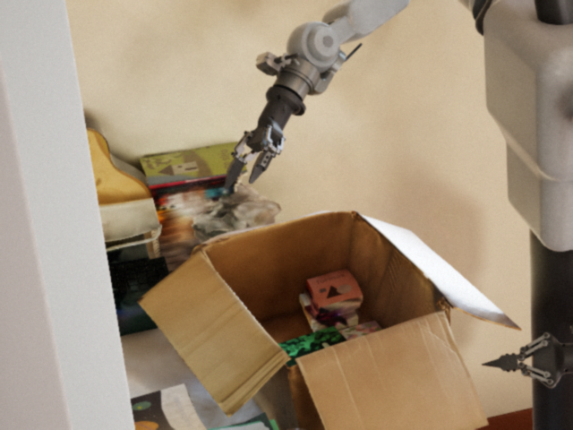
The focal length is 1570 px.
How far does the camera sit from the brown cardboard box located at column 236, row 276 (m)?
2.96
what depth is the small books located at column 331, row 295 at
In m, please.
2.96
Determine the distance from the small books located at column 331, row 295 to the brown cardboard box located at column 236, row 276. In m, please.
0.18
So how far is the surface at column 1, row 306 from the surface at column 156, row 53 (m)?
2.20
what depth is the surface at column 414, row 4 at
In m, please.
3.22
Given 2m, is the surface at column 243, row 292 nearer the camera than that? True or false?
false
